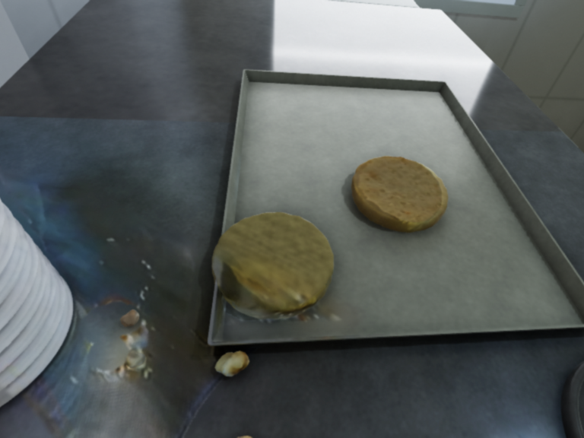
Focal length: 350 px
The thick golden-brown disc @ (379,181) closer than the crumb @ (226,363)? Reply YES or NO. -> NO
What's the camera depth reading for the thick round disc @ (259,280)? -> 0.222 m, roughly.
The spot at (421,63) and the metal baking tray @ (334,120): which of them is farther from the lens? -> The spot at (421,63), it's more distant.
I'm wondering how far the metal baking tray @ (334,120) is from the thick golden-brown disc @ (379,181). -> Close to 0.116 m.
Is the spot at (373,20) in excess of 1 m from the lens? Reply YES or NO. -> NO
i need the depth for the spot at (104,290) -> Maybe 0.233 m.
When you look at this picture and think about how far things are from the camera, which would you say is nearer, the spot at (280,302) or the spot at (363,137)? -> The nearer one is the spot at (280,302).
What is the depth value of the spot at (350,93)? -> Its depth is about 0.419 m.
